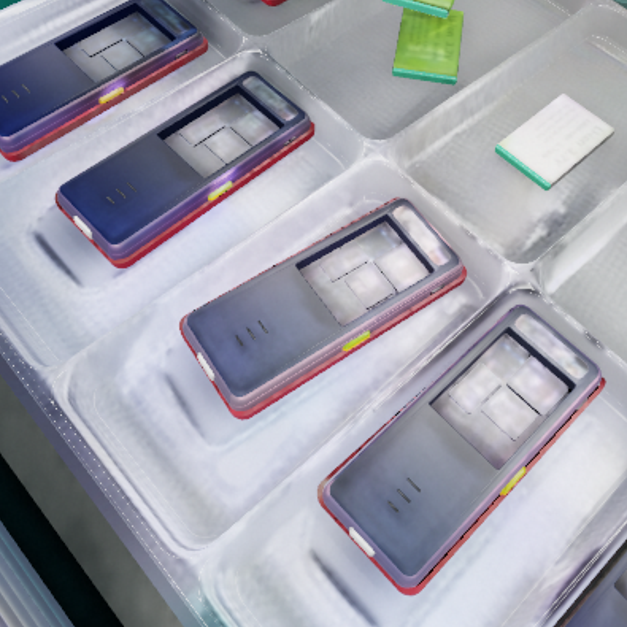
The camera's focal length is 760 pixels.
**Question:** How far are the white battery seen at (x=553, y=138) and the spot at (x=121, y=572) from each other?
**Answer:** About 288 millimeters.

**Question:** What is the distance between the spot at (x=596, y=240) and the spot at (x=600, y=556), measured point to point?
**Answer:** About 145 millimeters.

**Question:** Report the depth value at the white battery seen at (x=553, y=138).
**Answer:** About 369 millimeters.

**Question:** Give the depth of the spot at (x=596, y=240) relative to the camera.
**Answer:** About 343 millimeters.

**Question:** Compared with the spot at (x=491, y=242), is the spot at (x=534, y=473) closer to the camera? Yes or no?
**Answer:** Yes.

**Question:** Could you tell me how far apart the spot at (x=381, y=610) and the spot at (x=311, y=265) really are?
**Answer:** About 140 millimeters.

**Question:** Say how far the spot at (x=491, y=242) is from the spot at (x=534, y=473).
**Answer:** About 108 millimeters.

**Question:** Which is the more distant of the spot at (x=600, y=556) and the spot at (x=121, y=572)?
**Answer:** The spot at (x=121, y=572).

